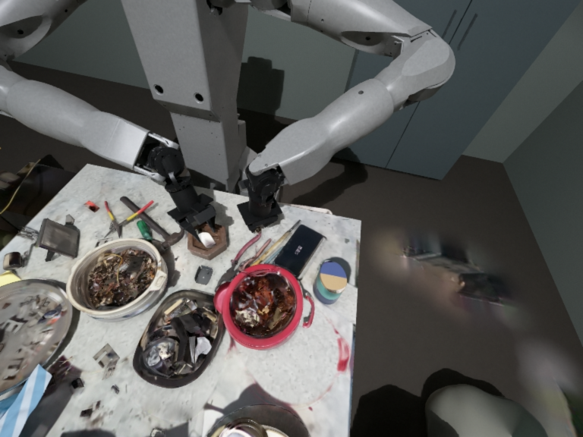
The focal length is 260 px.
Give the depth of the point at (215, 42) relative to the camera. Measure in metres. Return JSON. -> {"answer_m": 0.709}
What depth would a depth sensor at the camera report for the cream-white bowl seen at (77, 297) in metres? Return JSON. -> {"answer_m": 0.568}
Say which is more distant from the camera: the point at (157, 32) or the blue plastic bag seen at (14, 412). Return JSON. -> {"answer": "point at (157, 32)"}
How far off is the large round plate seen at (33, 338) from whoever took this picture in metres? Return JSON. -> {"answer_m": 0.565}
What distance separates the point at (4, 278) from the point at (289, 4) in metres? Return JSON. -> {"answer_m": 0.935}
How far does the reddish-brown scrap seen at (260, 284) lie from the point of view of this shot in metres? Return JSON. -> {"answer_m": 0.625}
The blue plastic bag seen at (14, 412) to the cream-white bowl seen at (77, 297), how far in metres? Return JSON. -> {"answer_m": 0.202}
